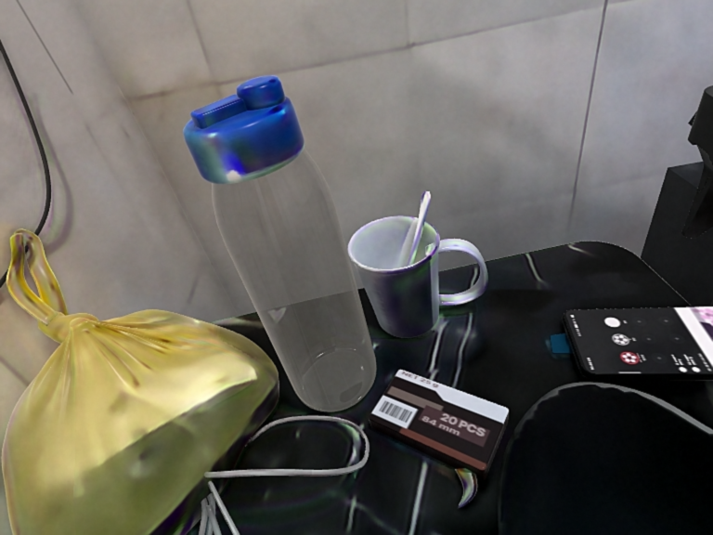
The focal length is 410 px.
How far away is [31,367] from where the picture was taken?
371 mm

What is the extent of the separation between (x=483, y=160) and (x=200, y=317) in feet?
1.917

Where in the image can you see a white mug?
[400,315]

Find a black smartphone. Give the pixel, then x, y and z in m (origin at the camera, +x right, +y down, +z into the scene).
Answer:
[618, 331], at (0.225, 0.055, 0.355)

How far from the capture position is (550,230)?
0.873 meters

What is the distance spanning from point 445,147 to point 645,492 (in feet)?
1.953

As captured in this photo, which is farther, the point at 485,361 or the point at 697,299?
the point at 697,299

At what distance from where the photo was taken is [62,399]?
11.54 inches

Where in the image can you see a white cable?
(343, 471)

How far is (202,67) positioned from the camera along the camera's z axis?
61.7 cm

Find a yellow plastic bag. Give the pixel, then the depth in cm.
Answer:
[170, 385], 30.2 cm

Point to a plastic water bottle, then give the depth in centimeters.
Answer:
(311, 345), 30.1 centimeters

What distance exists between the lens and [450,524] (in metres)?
0.276

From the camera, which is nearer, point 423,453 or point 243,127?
point 243,127

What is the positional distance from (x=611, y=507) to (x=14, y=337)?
47.5 centimetres

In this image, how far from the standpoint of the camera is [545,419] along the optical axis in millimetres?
312

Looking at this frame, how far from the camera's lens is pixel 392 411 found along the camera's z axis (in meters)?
0.330

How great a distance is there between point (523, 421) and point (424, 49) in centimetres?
55.3

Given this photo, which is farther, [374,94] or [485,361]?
[374,94]

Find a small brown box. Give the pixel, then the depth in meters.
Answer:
(453, 419), 0.315 meters

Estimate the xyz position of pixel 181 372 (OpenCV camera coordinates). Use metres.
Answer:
(-0.132, 0.079, 0.311)

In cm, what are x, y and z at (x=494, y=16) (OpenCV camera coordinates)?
(20.6, -37.5, 61.7)

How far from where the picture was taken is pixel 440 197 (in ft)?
2.611
